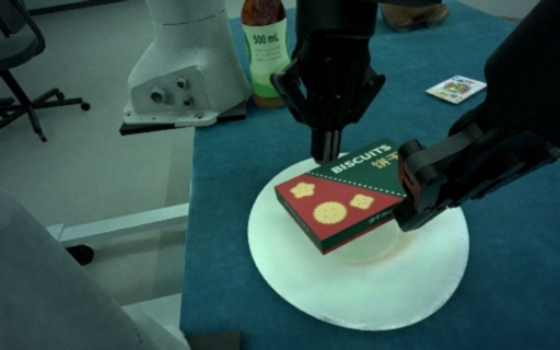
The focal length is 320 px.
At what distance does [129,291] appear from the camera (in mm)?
1116

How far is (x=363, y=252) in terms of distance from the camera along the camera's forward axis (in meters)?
0.303

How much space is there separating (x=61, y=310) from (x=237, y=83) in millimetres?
478

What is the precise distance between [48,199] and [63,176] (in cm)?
16.6

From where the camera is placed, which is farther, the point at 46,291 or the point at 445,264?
the point at 445,264

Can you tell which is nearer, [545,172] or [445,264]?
[445,264]

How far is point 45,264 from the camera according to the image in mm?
80

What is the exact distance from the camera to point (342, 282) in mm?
276

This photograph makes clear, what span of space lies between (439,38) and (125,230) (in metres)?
1.102

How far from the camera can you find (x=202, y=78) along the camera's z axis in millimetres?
468

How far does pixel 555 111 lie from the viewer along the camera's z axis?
0.130 m

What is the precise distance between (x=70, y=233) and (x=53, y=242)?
1243 mm

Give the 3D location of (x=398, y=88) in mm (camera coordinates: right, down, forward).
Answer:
(199, -146, 533)

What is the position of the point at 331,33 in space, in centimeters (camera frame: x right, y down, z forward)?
(4.4, -12.1, 27.1)

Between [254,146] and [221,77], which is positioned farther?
[221,77]

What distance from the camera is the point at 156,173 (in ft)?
5.228

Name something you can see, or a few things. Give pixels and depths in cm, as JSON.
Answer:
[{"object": "white king playing card", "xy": [463, 86], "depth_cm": 50.4}]

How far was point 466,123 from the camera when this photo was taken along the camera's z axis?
15.8cm
